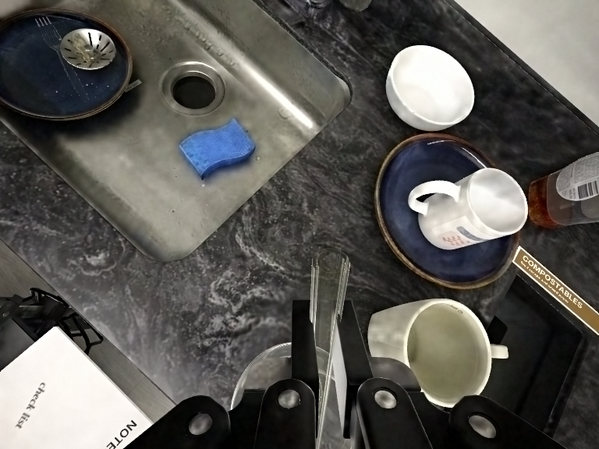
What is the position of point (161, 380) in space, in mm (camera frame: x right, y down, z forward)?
(-147, 168, 318)

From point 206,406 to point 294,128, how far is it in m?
0.580

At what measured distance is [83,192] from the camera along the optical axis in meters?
0.461

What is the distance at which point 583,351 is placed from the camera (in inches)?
17.35

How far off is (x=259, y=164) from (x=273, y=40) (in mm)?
215

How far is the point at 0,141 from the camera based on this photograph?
34.6 cm

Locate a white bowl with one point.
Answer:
(427, 84)

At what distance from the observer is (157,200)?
507 millimetres

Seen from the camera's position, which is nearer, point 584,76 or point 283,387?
point 283,387

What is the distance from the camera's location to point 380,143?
17.95 inches

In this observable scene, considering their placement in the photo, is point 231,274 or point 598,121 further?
point 598,121

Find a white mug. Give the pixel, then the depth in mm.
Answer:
[480, 203], 404 mm

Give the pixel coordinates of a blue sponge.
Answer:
(231, 150)

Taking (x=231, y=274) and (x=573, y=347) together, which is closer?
(x=231, y=274)

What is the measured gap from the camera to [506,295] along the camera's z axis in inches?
20.34

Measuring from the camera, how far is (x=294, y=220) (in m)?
0.396

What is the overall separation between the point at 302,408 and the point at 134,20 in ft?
2.489

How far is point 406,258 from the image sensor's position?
1.278 feet

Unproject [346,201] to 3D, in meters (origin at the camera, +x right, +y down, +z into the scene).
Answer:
(0.066, -0.032, 0.419)

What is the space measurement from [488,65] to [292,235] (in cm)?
38.6
